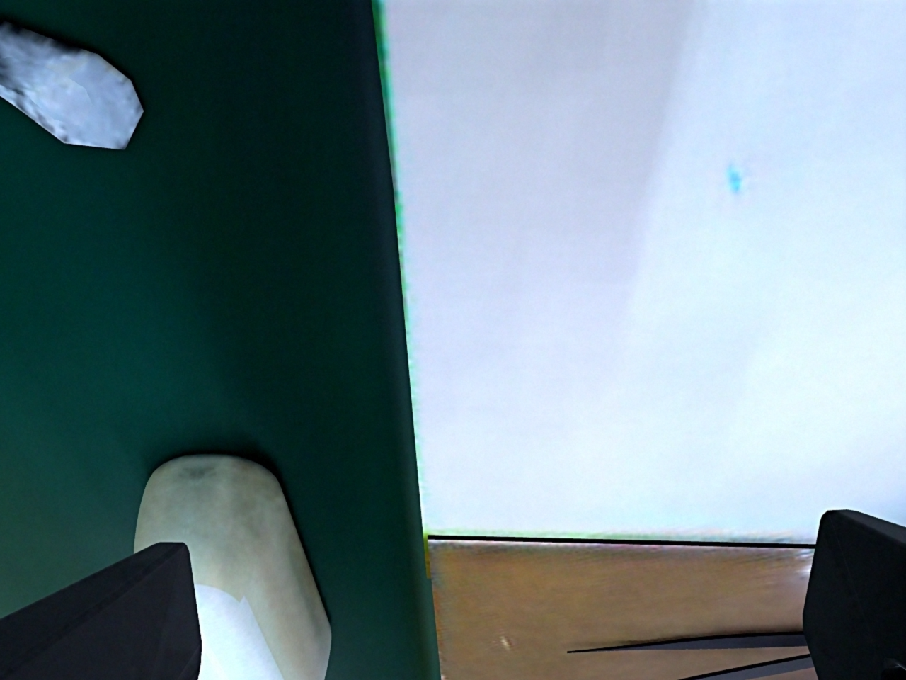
Q: Within 5 centimeters, is the end effector aimed at the small white scrap?
A: No
Q: Along the gripper's axis, how far is the small white scrap ahead of the jaws? Tell me briefly.
A: Approximately 7.7 centimeters.
Q: How far from the tips of my gripper is the black tweezers located at (774, 638)? Tell me briefly.
A: About 23.0 centimeters straight-line.
